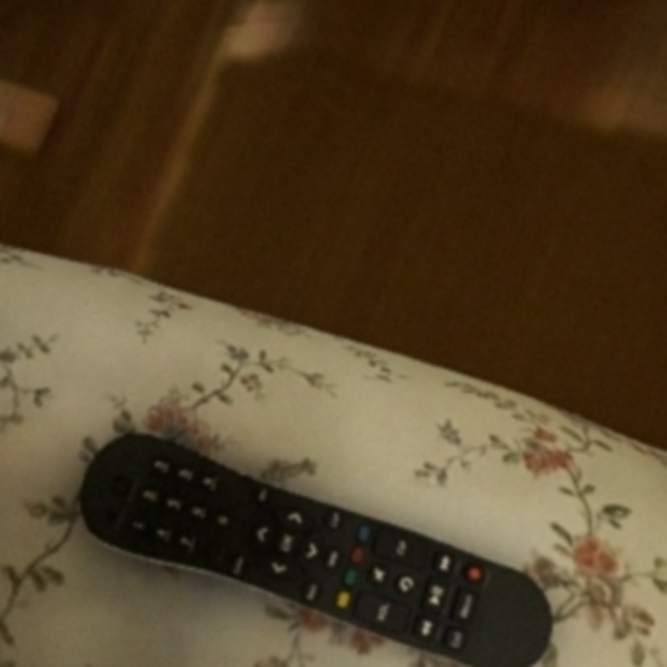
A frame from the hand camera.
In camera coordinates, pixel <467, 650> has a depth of 22 centimetres.
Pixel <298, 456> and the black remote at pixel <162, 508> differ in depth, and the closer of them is the black remote at pixel <162, 508>.
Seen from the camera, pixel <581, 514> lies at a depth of 26 centimetres.
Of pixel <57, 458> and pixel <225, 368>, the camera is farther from pixel <225, 368>.
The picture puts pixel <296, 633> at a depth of 22 centimetres.
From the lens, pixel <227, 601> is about 22 centimetres away.
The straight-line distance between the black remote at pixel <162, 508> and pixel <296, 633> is 8 centimetres.
